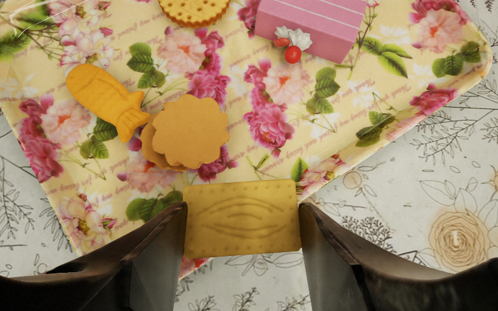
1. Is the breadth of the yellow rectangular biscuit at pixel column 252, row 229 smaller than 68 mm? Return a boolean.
True
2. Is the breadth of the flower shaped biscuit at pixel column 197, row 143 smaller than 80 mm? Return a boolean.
True
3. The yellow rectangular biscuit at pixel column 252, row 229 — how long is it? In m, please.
About 0.051 m.
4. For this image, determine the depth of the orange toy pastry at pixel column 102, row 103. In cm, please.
The depth is 19.7 cm.
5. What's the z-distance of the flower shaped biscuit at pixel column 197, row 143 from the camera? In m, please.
Roughly 0.182 m.
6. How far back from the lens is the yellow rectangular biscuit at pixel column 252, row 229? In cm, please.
Estimated at 14.5 cm.
